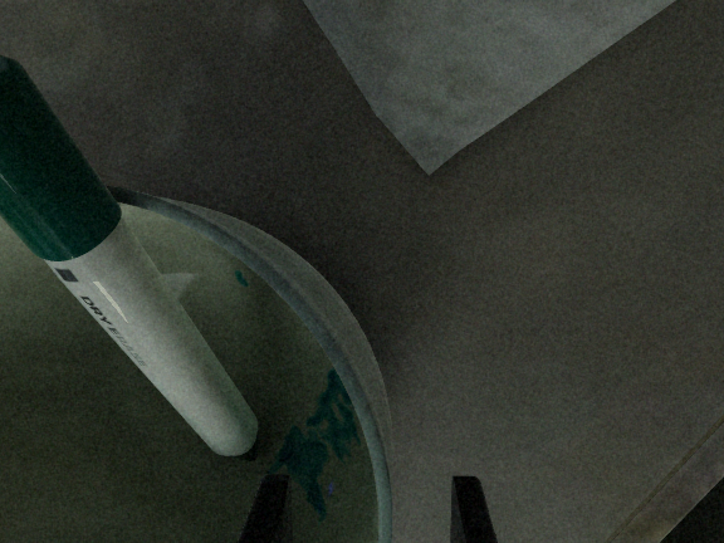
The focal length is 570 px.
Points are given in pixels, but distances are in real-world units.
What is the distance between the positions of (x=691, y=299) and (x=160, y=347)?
0.154 m

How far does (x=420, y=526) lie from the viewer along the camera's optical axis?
21.4 centimetres

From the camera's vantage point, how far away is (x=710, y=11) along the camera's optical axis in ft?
0.508

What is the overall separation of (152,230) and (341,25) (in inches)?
3.48

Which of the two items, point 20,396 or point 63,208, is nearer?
point 63,208

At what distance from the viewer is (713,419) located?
17.7 centimetres

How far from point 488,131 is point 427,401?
9.5cm

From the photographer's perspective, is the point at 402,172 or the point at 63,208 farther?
the point at 402,172

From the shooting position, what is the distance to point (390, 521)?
13.0cm

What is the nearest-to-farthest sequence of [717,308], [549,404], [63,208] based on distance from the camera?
[63,208] → [717,308] → [549,404]

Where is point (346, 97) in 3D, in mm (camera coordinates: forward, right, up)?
(188, -5, 57)

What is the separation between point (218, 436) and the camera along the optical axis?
0.181 metres

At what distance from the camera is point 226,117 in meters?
0.201

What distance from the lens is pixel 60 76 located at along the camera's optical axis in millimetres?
216

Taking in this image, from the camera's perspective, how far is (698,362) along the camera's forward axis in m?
0.175

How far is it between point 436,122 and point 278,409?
0.381 ft

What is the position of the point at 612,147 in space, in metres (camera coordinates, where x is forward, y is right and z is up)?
(0.169, 0.076, 0.037)
